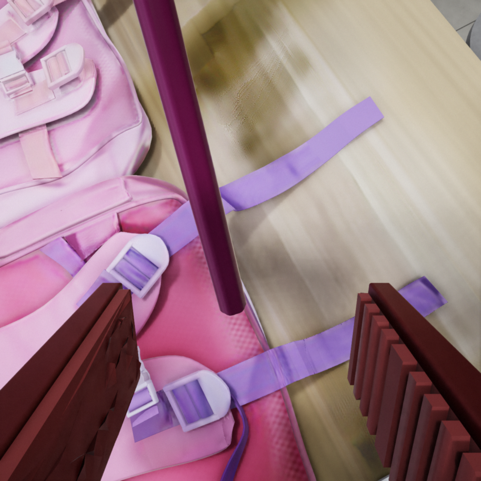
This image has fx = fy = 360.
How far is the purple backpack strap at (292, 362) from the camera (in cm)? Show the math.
Physical span ≈ 2.5 cm
Endpoints: (285, 344), (300, 379)
Apparent span = sqrt((300 - 285)^2 + (379 - 344)^2) = 38 px
Depth = focal length * physical span / apparent span = 360 * 2.5 / 38 = 23.7 cm
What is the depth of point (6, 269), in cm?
27.2
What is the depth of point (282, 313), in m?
0.29
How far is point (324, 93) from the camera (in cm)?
33.5
